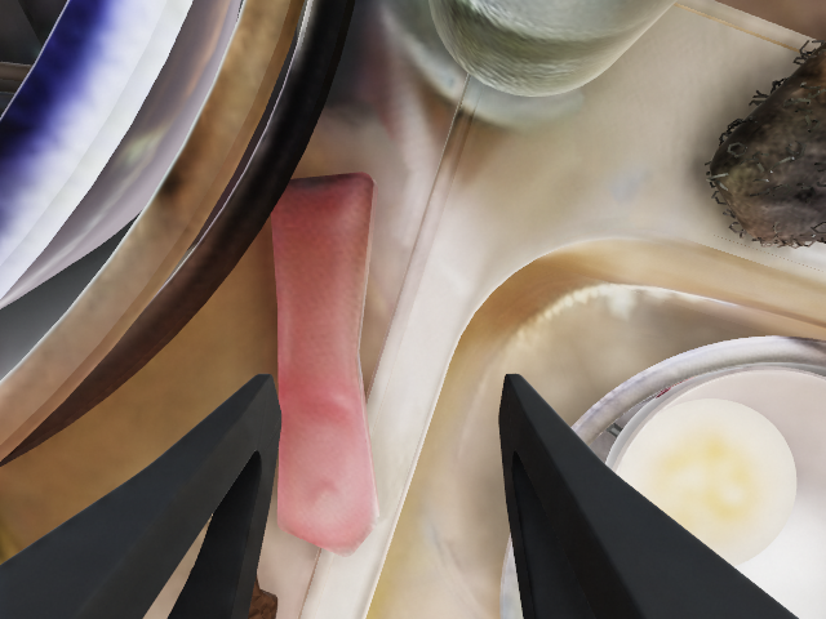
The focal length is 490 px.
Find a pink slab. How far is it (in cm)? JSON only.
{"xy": [336, 516], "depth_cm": 17.2}
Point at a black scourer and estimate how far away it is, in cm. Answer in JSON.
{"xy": [780, 150], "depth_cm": 14.5}
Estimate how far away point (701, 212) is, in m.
0.176
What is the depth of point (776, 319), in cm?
27.1
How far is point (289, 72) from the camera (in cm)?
9.1
